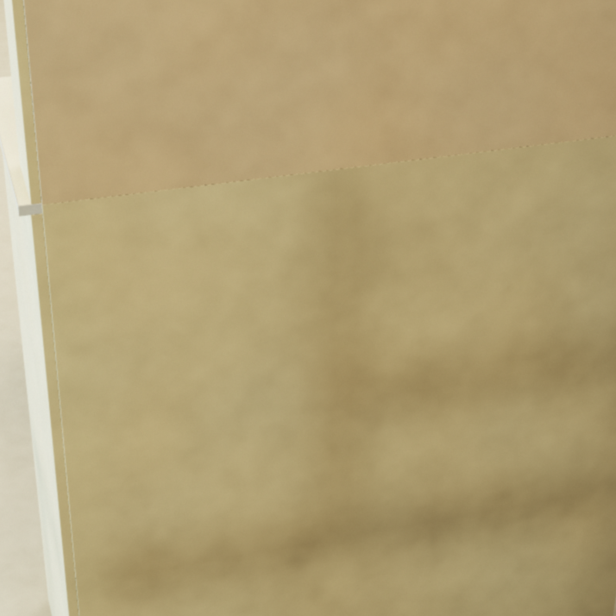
Q: how about point (493,284), is it farther than 3 feet from the camera
A: yes
Q: From where this photo was taken, how far away is point (415,187), in feet? Leave out the unit.
A: 4.8
Q: Depth to point (271,164), please. Answer in feet. Leave out the unit.
A: 4.7
Q: Can you tell if point (581,289) is more than 9.9 feet away from the camera?
A: no
Q: If I drew a straight line from point (587,175) to point (271,164), how long would it be, in feet? Leave out the unit.
A: 1.0
Q: How far is point (500,281) from me, looking through this camera, in feet? Leave out the unit.
A: 5.1
Q: Range to point (587,175), in feet? Leave out the unit.
A: 5.0
